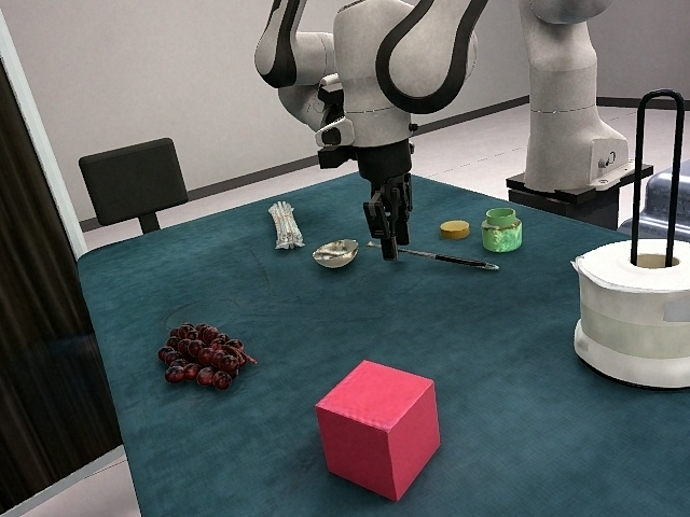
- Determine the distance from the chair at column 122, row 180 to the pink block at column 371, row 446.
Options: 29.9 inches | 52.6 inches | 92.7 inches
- 52.6 inches
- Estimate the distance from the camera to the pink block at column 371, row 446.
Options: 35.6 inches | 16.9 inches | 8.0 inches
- 16.9 inches
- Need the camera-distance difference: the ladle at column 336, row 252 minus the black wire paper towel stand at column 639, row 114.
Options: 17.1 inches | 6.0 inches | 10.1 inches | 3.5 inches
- 17.1 inches
